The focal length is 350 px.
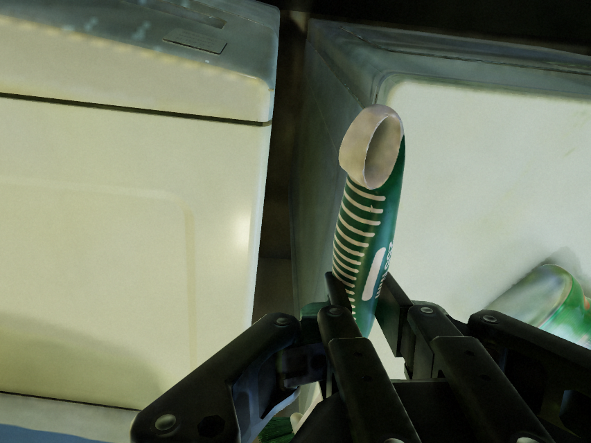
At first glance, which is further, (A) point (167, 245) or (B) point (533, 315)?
(B) point (533, 315)

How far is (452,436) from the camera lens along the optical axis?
0.073 meters

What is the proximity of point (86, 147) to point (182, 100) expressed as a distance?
0.062 meters

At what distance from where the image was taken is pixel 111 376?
300 millimetres

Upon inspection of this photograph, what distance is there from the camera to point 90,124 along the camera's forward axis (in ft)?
0.597

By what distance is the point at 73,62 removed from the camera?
0.167m

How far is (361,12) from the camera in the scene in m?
1.014

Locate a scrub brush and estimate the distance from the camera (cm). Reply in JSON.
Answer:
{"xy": [366, 255], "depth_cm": 13.6}

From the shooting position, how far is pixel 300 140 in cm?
98.8

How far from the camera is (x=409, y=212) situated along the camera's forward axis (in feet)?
1.053

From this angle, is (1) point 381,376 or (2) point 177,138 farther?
(2) point 177,138

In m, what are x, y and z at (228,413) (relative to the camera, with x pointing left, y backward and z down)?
(0.015, -0.075, 0.042)

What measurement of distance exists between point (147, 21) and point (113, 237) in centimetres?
13.3

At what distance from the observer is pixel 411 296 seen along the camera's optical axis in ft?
1.246

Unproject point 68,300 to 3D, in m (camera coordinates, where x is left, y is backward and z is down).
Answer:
(0.167, -0.251, 0.058)

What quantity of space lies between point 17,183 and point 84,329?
0.128 meters

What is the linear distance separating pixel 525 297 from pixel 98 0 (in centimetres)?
44.6

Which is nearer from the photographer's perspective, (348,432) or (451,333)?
(348,432)

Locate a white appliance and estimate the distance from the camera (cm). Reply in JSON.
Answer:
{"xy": [421, 48], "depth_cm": 49.1}
